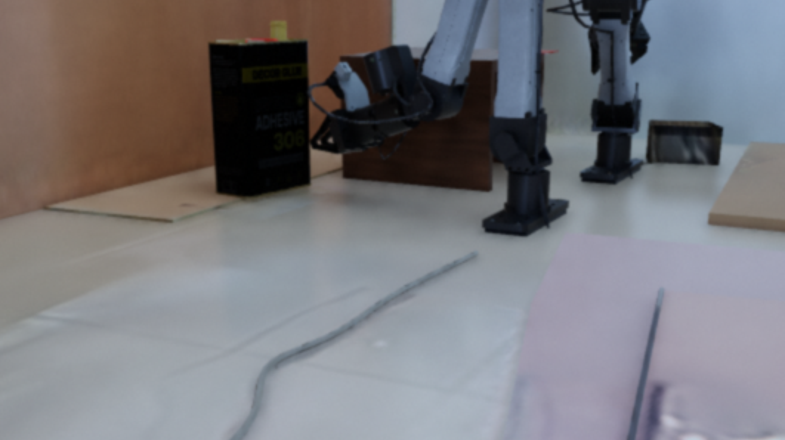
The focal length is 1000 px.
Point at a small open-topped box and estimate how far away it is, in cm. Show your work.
Position in the image: (673, 136)
Endpoints: (647, 141), (721, 143)
Apparent span = sqrt((721 - 647)^2 + (143 - 141)^2) = 74 px
Real span ≈ 14.1 cm
Distance = focal length * real span / apparent span = 1000 * 14.1 / 74 = 190.5 cm
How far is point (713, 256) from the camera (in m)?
1.300
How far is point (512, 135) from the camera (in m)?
1.435
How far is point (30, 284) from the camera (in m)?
1.197
